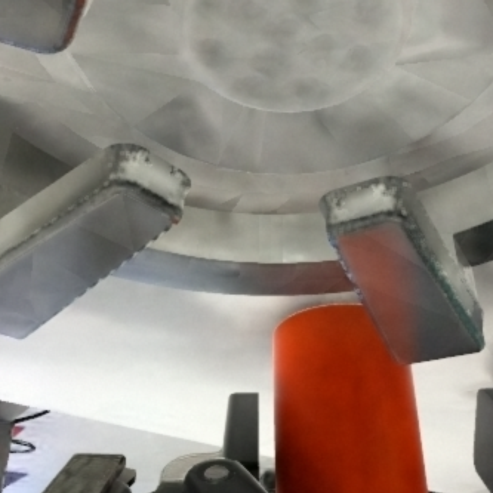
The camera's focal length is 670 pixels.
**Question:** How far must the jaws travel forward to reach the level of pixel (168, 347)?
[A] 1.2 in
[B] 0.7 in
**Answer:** B

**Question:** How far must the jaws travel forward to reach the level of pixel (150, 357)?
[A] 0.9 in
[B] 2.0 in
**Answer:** A

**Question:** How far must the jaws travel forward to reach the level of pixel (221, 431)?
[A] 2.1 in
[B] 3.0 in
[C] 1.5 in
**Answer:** B

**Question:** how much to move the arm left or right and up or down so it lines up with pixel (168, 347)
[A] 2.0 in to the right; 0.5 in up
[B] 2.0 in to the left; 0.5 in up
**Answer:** B

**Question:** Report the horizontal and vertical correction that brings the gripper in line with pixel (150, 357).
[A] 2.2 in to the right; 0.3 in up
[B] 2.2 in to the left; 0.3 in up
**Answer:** B

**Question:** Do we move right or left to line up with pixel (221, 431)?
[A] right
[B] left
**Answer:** B

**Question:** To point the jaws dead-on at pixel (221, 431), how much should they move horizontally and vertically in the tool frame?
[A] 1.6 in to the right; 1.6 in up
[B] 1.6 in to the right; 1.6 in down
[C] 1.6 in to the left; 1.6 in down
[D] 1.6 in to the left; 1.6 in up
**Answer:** C

